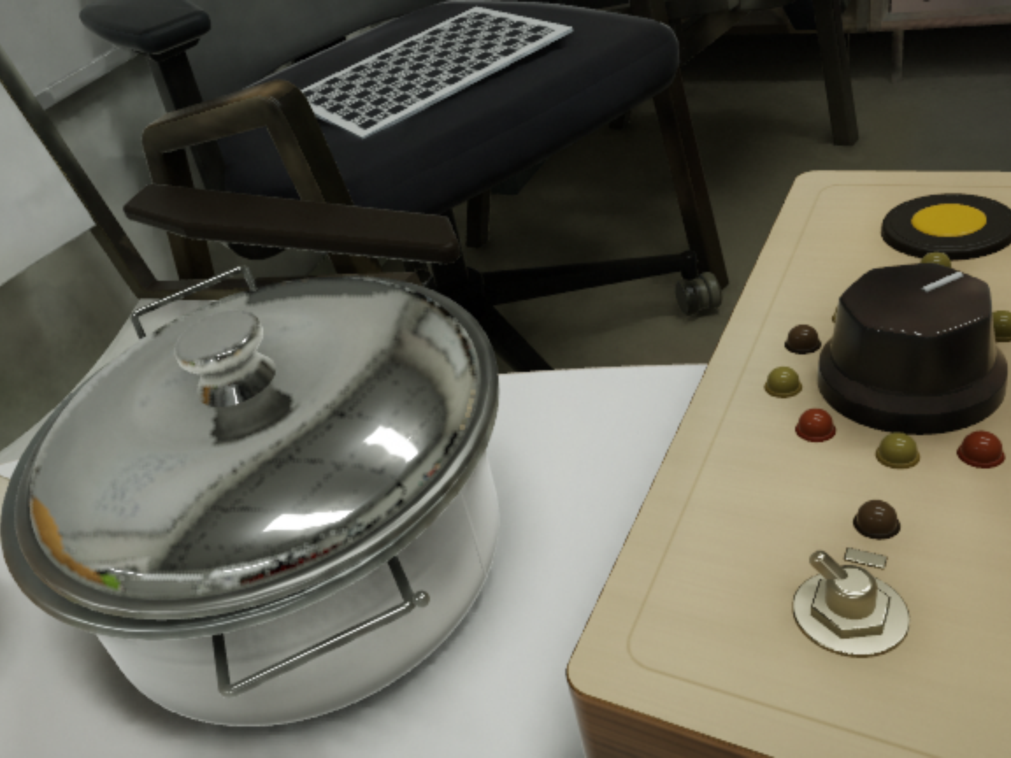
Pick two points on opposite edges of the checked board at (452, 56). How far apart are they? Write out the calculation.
True span ~ 29.5 cm
Edge pixels: (322, 119), (531, 19)
Span in pixels = sqrt((531 - 322)**2 + (119 - 19)**2) = 232 px
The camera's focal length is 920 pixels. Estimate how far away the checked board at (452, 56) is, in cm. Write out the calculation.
Distance from the camera = focal length * true span / span in pixels = 920 * 29.5 / 232 = 117.0 cm
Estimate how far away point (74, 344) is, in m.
1.28
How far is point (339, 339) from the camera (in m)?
0.17
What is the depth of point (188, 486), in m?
0.15
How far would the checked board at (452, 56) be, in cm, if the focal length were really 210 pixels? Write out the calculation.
Distance from the camera = focal length * true span / span in pixels = 210 * 29.5 / 232 = 26.7 cm
